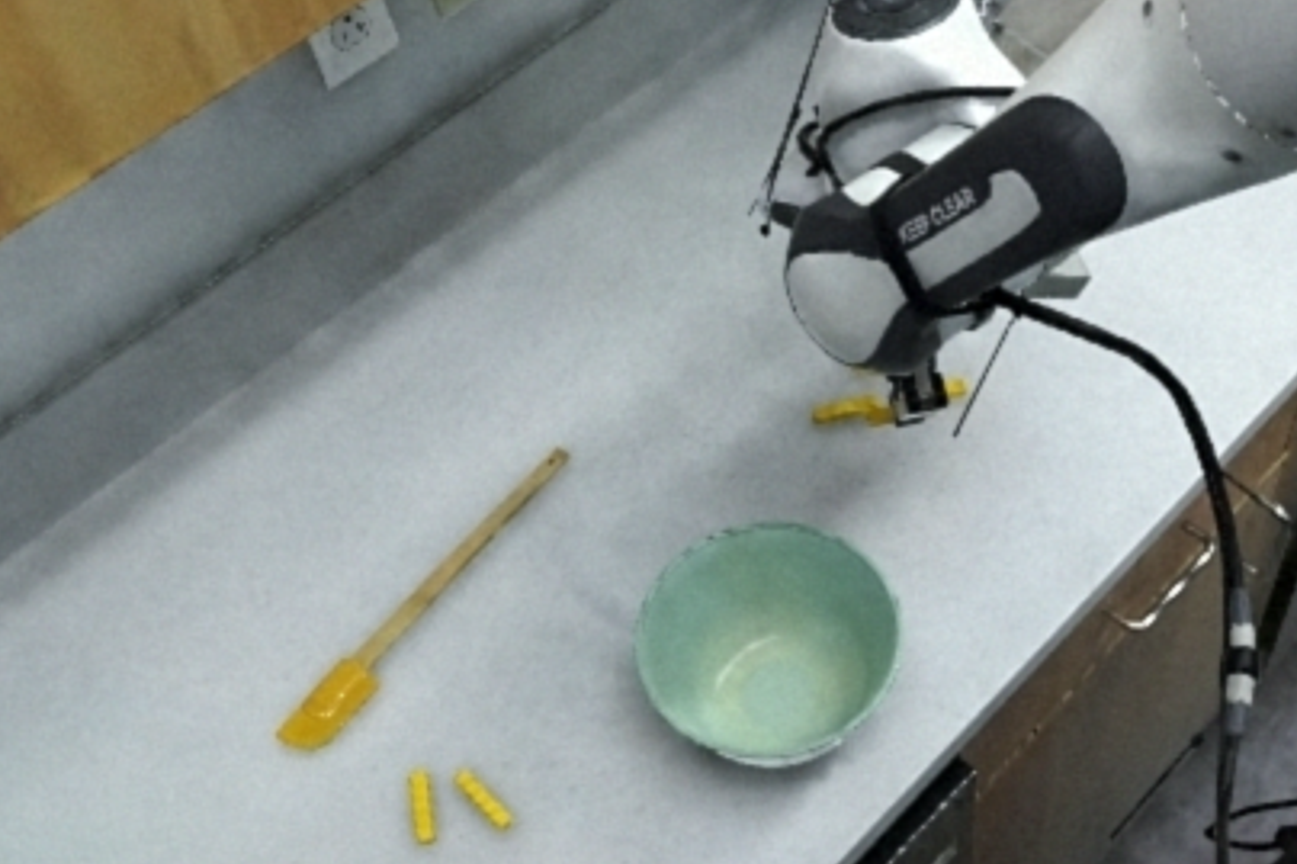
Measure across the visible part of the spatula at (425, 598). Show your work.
Actual size ≈ 28.8 cm
Opposite edges: (293, 748), (561, 446)
Size in pixels = √((561 − 293)² + (748 − 446)²) = 404 px
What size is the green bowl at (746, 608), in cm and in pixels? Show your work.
Actual size ≈ 16.7 cm
Opposite edges: (677, 731), (860, 549)
Size in pixels = √((860 − 677)² + (731 − 549)²) = 258 px
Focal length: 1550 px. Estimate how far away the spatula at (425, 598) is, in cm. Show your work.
Distance from the camera = focal length × actual size / size in pixels = 1550 × 28.8 / 404 = 110.5 cm
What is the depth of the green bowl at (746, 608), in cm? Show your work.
Distance from the camera = focal length × actual size / size in pixels = 1550 × 16.7 / 258 = 100.3 cm
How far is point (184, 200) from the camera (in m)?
1.115
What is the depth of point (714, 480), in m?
1.141
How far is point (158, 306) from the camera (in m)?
1.149
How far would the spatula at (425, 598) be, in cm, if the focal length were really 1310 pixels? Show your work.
Distance from the camera = focal length × actual size / size in pixels = 1310 × 28.8 / 404 = 93.4 cm
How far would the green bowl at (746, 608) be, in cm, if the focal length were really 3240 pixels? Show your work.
Distance from the camera = focal length × actual size / size in pixels = 3240 × 16.7 / 258 = 209.7 cm
